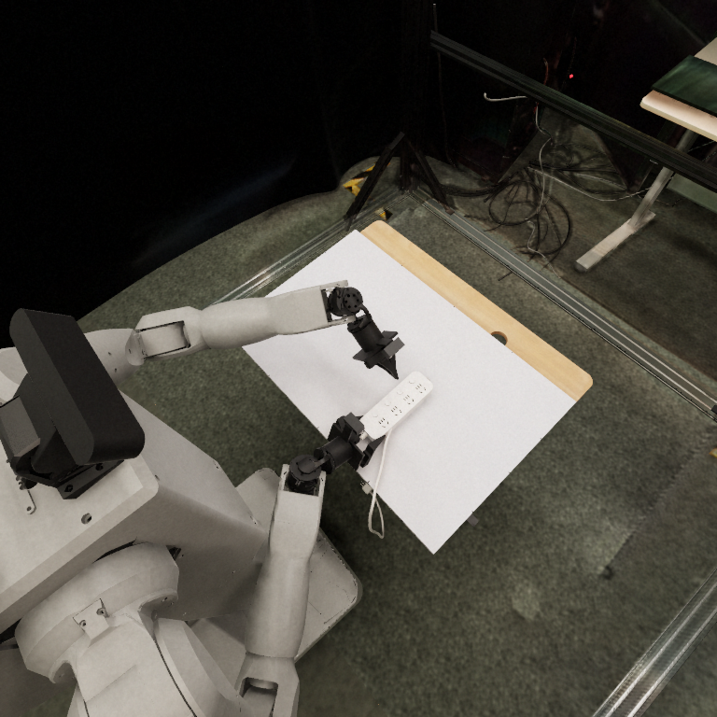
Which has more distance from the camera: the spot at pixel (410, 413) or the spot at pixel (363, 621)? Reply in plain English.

That's the spot at pixel (363, 621).

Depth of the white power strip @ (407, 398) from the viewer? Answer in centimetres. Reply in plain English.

About 108.5 cm.

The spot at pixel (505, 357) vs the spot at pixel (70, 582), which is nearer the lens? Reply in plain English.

That would be the spot at pixel (70, 582).

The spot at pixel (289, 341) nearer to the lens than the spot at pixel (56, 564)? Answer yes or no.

no

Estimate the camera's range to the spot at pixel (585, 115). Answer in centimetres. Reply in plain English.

145.2 cm or so.

